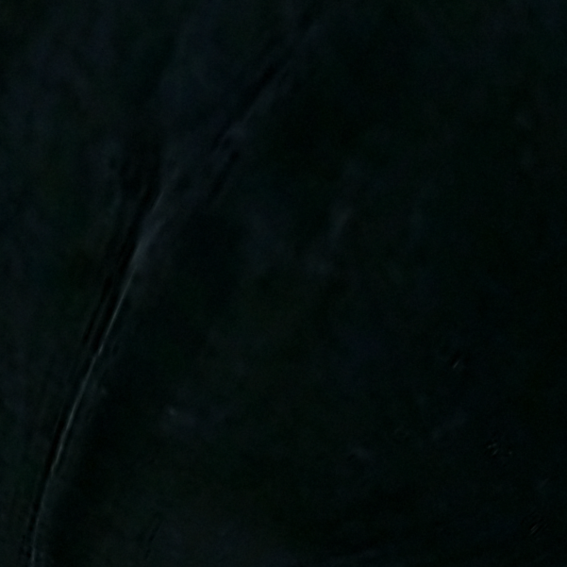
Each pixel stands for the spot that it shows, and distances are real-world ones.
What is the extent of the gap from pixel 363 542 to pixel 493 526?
0.134 ft

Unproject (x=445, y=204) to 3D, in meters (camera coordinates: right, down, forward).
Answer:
(0.036, -0.018, 0.106)

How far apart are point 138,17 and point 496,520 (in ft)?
0.554

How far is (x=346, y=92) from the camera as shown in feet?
0.334

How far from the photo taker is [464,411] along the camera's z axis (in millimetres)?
118

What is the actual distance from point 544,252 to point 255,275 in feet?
0.228

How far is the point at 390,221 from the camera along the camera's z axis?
108 mm

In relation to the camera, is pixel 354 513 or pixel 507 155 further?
pixel 354 513

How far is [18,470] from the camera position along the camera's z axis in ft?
0.458

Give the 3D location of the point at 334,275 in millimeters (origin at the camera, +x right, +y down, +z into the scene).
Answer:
(12, -2, 112)

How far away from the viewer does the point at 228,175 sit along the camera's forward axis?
0.358ft

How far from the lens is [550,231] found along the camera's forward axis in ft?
0.341

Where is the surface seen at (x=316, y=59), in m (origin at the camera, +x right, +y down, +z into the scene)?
(0.006, -0.049, 0.100)

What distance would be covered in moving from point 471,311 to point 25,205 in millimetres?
116

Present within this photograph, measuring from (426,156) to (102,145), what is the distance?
0.076 metres

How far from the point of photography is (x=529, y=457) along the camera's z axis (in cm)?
12.0

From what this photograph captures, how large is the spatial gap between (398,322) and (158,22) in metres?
0.091

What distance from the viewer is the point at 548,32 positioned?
0.092 m

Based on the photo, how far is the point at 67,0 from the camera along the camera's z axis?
101 mm
